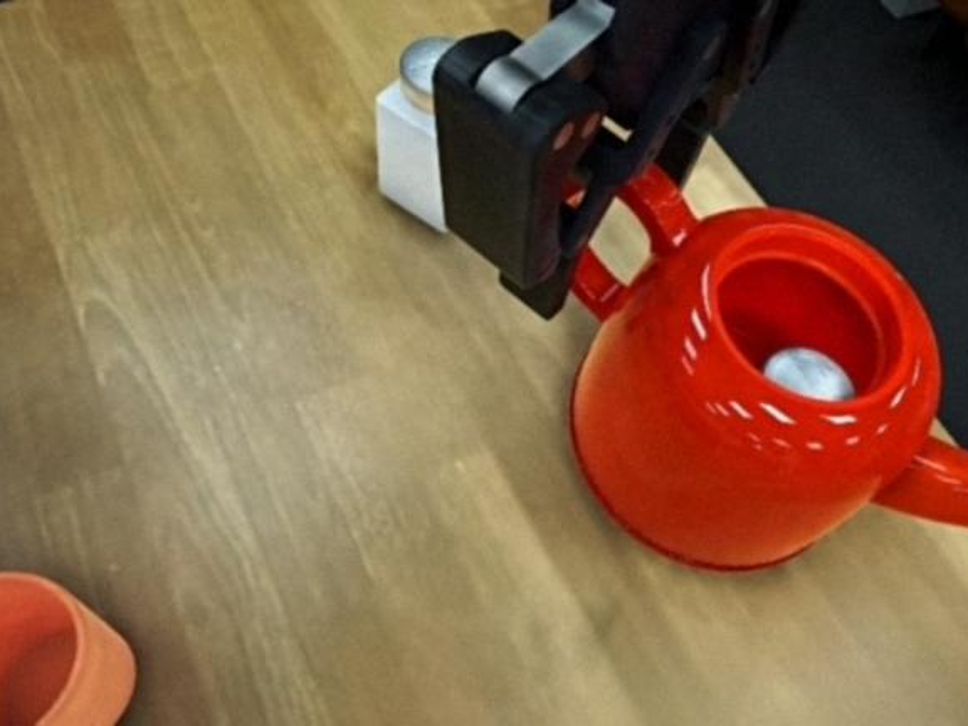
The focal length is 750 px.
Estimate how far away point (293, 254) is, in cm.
29.0
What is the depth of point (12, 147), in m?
0.290
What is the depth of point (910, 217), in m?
1.451
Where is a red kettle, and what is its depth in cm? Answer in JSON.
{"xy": [730, 441], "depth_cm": 19.9}
